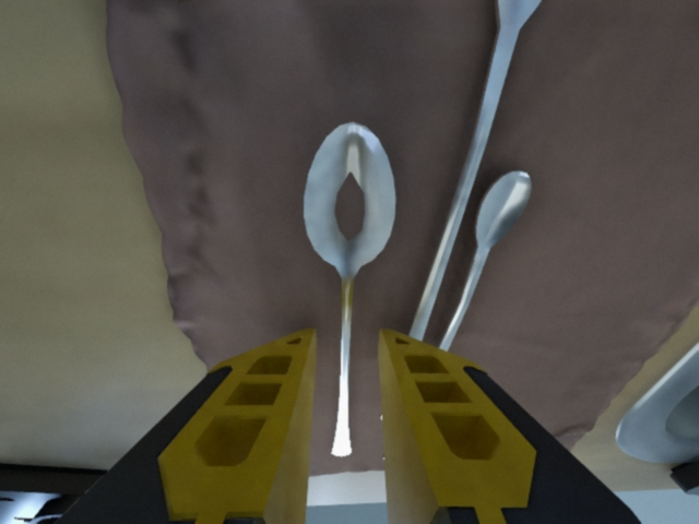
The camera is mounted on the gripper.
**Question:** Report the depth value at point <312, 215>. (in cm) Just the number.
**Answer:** 7.0

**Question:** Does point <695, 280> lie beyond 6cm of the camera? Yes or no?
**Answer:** Yes

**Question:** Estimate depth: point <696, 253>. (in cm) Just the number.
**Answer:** 8.4

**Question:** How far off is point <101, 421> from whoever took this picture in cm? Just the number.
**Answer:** 13.1

